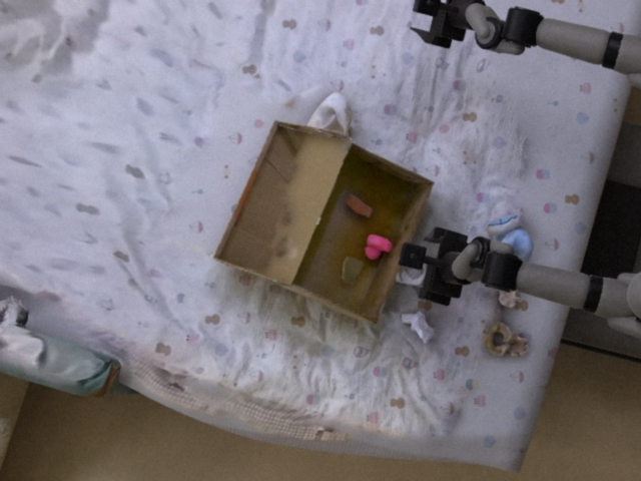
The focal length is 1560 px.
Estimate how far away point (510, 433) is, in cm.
289.6
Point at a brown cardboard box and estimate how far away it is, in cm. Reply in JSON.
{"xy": [298, 225], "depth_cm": 281.4}
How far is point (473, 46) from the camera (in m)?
2.974
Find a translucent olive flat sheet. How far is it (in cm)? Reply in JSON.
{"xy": [351, 265], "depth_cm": 291.6}
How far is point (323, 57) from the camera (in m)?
2.968
